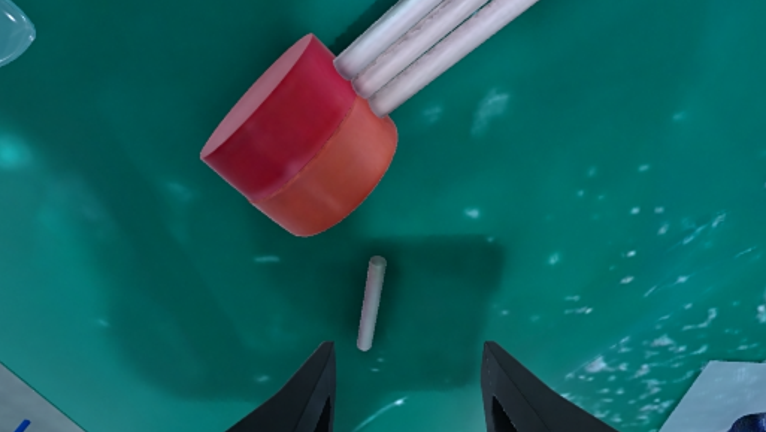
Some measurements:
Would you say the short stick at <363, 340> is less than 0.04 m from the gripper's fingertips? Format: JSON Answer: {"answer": true}
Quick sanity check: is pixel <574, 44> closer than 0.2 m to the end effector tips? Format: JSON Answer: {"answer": true}
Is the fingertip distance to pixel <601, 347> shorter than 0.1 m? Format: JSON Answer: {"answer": true}
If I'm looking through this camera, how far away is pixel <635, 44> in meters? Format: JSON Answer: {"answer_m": 0.10}
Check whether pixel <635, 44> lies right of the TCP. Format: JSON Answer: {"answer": true}
